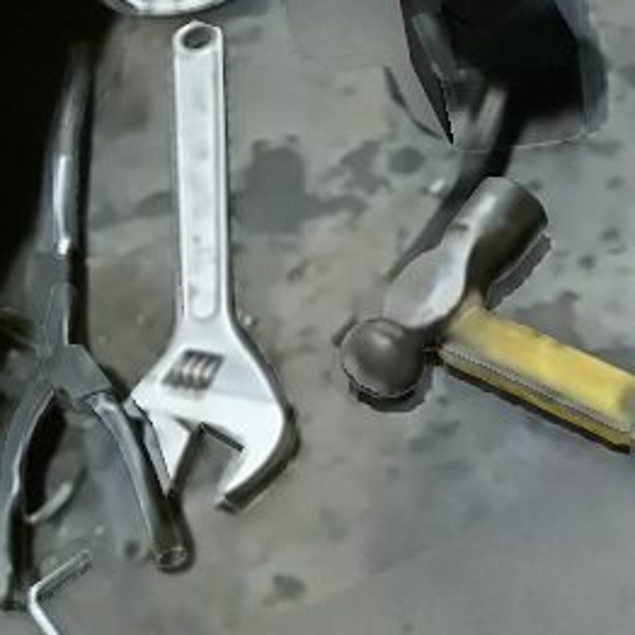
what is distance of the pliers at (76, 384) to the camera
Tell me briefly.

73.2 centimetres.

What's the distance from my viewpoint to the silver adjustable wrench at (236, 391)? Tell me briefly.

Maybe 72.1 centimetres.

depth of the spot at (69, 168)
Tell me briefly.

The spot at (69, 168) sits about 82.1 centimetres away.

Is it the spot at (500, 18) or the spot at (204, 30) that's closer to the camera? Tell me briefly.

The closer one is the spot at (500, 18).

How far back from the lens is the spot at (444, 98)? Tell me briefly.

The spot at (444, 98) sits about 76.6 centimetres away.

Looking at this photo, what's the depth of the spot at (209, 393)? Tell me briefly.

I'd say 72.3 centimetres.

